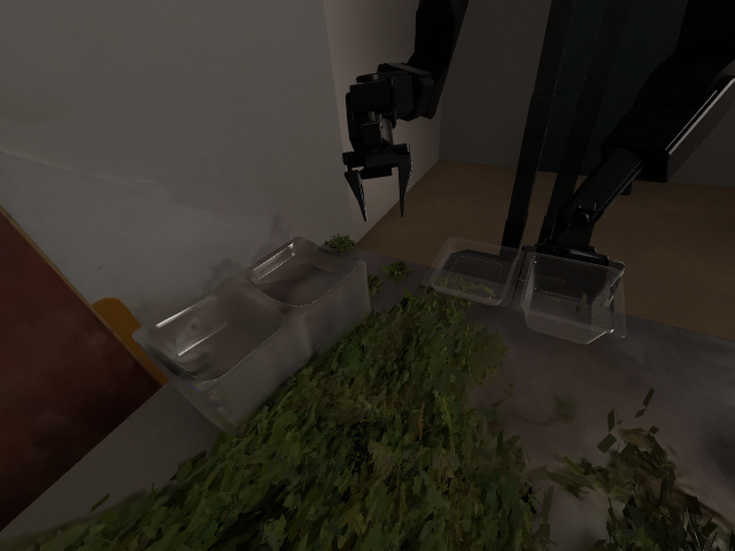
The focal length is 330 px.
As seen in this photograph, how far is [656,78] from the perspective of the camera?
541mm

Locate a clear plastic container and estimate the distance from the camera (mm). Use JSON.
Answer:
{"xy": [544, 278], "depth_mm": 467}

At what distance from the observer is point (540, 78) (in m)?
0.718

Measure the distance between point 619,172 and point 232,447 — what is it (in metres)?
0.669

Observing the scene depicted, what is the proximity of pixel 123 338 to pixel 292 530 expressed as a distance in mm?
931

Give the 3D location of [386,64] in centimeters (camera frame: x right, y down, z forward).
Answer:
(3.8, -42.0, 65.4)

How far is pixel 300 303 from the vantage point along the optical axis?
0.380m

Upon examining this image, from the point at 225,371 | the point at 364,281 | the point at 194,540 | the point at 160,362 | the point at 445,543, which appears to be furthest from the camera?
the point at 364,281

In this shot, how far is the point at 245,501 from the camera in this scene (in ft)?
0.910

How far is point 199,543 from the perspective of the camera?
252 mm

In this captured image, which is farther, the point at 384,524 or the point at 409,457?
the point at 409,457

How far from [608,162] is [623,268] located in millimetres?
209

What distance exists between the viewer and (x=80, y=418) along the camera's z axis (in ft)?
2.662

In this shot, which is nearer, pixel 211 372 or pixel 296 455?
pixel 296 455

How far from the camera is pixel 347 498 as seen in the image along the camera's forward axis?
9.92 inches

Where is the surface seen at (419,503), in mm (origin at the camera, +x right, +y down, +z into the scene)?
(39, 169, 243)

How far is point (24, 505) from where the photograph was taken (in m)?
0.743

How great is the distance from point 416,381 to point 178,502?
0.240 meters
